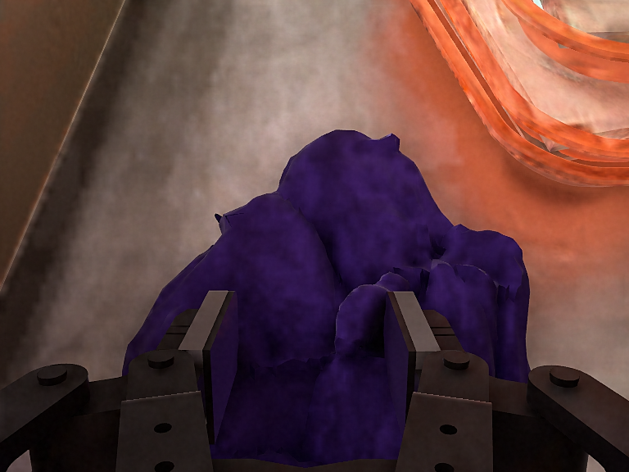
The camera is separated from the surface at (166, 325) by 16.8 cm.
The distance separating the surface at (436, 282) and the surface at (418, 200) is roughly 3.5 cm.
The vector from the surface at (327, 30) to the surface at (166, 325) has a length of 19.1 cm.
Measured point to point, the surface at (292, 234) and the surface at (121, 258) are 7.6 cm apart.
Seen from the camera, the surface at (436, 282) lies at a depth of 17.4 cm.
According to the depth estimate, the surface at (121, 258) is 22.4 cm from the camera.
